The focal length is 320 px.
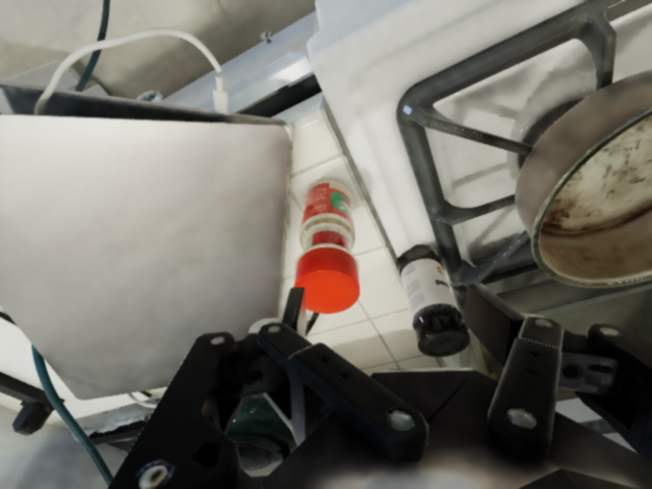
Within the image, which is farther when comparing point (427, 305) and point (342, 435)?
point (427, 305)

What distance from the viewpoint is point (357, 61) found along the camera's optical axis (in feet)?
0.737

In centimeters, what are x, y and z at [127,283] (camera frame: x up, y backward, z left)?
(-3.6, -29.7, 18.3)

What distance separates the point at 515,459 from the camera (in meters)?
0.066

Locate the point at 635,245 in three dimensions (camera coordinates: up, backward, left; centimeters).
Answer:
(0.0, -27.3, -26.2)

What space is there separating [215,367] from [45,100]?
22.9 centimetres

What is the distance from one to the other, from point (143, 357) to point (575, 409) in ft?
1.991

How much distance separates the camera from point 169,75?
1.070 metres

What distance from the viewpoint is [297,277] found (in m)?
0.206

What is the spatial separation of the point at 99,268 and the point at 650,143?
45.1 cm

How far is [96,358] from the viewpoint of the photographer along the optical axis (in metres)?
0.355

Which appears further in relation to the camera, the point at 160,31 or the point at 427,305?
the point at 427,305

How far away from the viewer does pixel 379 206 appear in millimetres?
305

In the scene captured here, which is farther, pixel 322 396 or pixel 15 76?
pixel 15 76

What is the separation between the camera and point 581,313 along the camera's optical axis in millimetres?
375

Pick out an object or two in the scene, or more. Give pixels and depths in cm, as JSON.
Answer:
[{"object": "red lid spice bottle", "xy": [331, 210], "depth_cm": 24.7}, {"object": "black lid spice bottle", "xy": [432, 287], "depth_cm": 29.7}, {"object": "stove burner grate", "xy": [459, 76], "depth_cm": 22.7}]

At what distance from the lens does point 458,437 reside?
0.072 m

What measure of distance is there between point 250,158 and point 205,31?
0.997m
